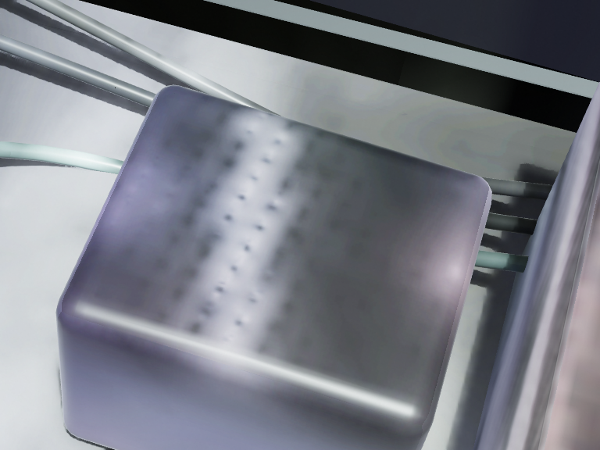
how far behind the grey box @ (266, 246), depth-wise, is pixel (65, 250)? Use cm. Reply in plain English.
My estimate is 7.5 cm.
Which has the larger distance to the camera, pixel (367, 128) or pixel (422, 286)? Reply in plain English.
pixel (367, 128)
How far does pixel (460, 247) lie from the point of view of this shot? Use cm. Reply in plain English.
That's 35.4 cm.
Can you tell how far pixel (80, 244) is from the camera? Use cm. Reply in plain English.
It's roughly 42.4 cm from the lens.
What's the camera's distance to pixel (175, 44)? Use cm. Reply in plain English.
Roughly 47.3 cm from the viewpoint.
Please estimate how far the grey box @ (266, 246) lies from pixel (65, 250). Use cm. Reply in plain English.
9.8 cm or so.
Please tell me the depth of pixel (372, 299) as seen from the camera. Use cm. Reply in plain English.
The depth is 34.2 cm.
